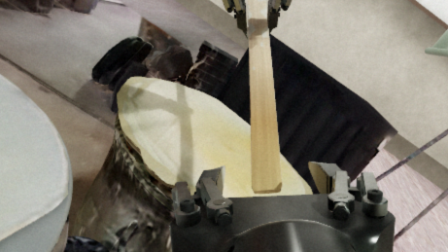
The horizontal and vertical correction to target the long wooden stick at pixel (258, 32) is 0cm left and 13cm up.
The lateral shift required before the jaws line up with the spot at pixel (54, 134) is 21cm left.
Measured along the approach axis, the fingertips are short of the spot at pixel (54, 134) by 7cm.
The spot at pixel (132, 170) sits 27cm from the gripper's fingertips.
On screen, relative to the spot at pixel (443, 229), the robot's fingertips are higher.
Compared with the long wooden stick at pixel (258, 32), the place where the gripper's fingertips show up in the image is lower.
